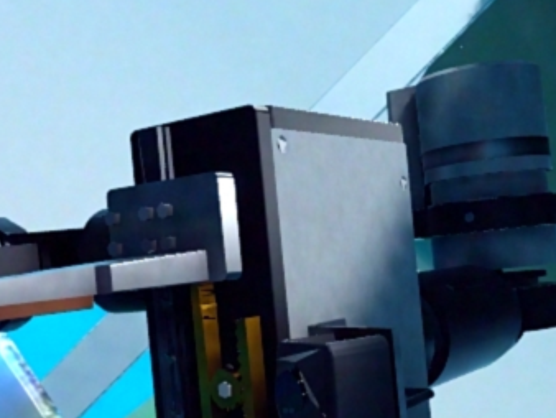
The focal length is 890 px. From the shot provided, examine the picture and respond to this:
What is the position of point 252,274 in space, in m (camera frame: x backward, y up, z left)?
(-0.226, -0.017, 0.007)

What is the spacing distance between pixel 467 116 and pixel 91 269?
0.237 metres

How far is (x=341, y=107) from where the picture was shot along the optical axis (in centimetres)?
64.2

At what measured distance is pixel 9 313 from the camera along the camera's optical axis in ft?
0.560

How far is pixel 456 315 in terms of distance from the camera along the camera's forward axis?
0.314 metres

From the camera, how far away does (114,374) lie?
0.624m

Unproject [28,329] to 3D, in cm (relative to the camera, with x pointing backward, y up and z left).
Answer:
(-141.6, -19.5, 40.4)

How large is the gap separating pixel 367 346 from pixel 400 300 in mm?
81

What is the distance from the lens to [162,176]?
0.235 meters

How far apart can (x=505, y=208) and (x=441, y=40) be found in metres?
0.294

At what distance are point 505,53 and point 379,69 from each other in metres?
0.270

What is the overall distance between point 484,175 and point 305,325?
7.08 inches

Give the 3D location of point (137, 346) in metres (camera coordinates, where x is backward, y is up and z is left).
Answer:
(-0.626, -0.098, 0.100)

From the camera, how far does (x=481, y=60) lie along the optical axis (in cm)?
92.8

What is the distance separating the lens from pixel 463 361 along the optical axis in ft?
1.051

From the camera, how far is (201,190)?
215 mm

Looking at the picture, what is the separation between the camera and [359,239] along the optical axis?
0.260 metres
